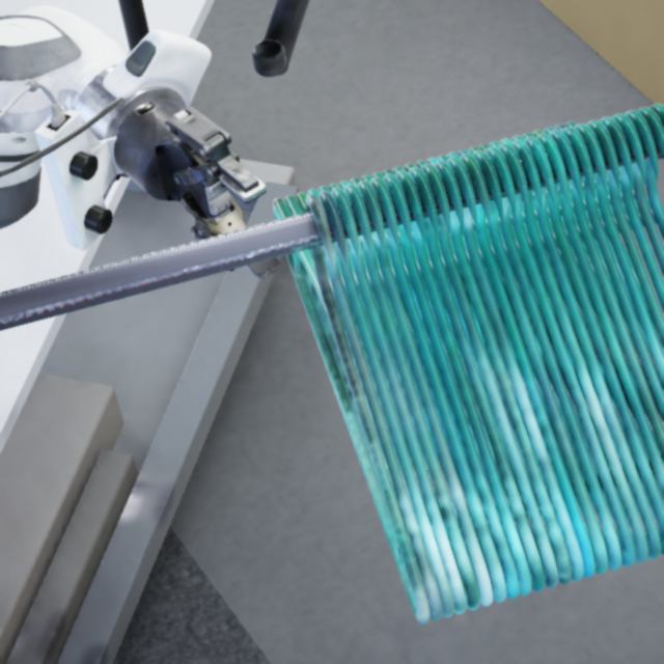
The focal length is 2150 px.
What distance separates point (x=176, y=176) from the camera? Answer in metres. A rough figure will do. -> 1.8 m
For this image, determine the depth of the silver clothes rail at (x=261, y=244). Answer in metres. A rough figure will do. -> 1.5 m
Need depth of the green hanger at (x=409, y=562) from the camera. Answer in metres. A rough figure will do. -> 1.5 m
How far is point (x=193, y=611) from where the picture was taken? Answer in metres. A rough figure will do. -> 3.2 m
Work out how far point (x=521, y=264) is from the silver clothes rail at (x=261, y=244). Answer in metres. A rough figure will do. -> 0.2 m
Give me the range from the camera to point (x=502, y=192). Answer in metres. A rough figure will do. -> 1.5 m
